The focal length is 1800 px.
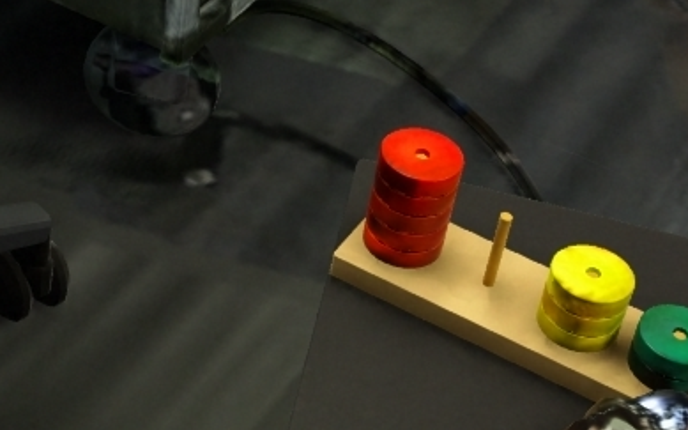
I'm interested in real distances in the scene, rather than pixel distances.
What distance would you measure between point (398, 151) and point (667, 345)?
13.9 cm

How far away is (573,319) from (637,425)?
0.067 metres

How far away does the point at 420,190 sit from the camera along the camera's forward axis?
761 millimetres

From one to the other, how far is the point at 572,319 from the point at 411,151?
0.099 metres

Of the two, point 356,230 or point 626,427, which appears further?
point 356,230

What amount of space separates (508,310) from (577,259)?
3.9 cm

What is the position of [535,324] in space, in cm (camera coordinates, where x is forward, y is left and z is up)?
(77.7, -8.2, -4.7)

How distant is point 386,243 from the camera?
78.4 centimetres

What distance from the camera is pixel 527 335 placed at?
771mm

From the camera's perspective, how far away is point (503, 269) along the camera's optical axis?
801 mm

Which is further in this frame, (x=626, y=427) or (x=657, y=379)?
(x=657, y=379)

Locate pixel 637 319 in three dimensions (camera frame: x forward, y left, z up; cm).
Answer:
(78.9, -12.9, -4.6)

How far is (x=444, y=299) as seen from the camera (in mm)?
780

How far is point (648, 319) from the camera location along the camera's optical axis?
0.759m

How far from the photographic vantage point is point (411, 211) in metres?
0.769

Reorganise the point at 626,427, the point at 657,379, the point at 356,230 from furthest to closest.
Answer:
the point at 356,230
the point at 657,379
the point at 626,427

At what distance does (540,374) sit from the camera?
76.9 cm
